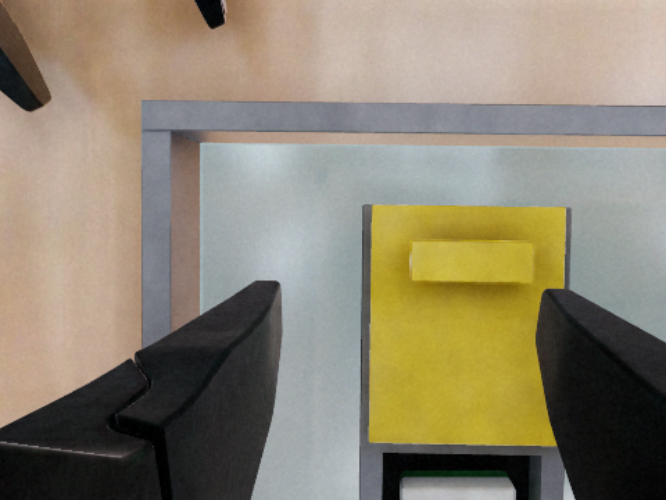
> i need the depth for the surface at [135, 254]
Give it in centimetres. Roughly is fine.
roughly 19 centimetres
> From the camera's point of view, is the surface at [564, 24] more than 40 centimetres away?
no
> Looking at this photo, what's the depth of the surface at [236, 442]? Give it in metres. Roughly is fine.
roughly 0.09 metres
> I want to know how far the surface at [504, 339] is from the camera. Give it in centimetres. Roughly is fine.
roughly 14 centimetres
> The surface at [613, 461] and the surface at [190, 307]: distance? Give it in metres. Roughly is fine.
roughly 0.10 metres
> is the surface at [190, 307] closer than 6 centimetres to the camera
no
